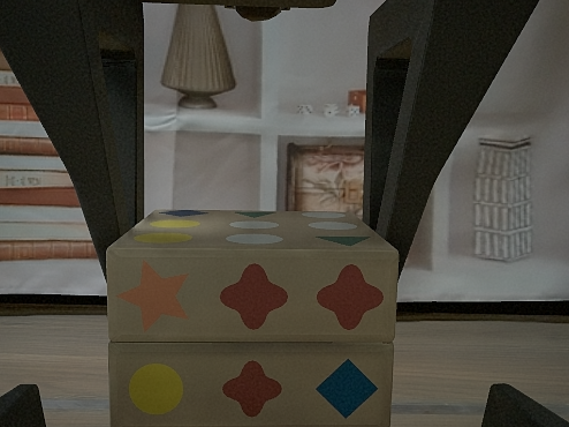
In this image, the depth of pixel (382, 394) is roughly 5 inches.
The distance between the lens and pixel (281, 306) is 5 inches.
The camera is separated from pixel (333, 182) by 26 inches.
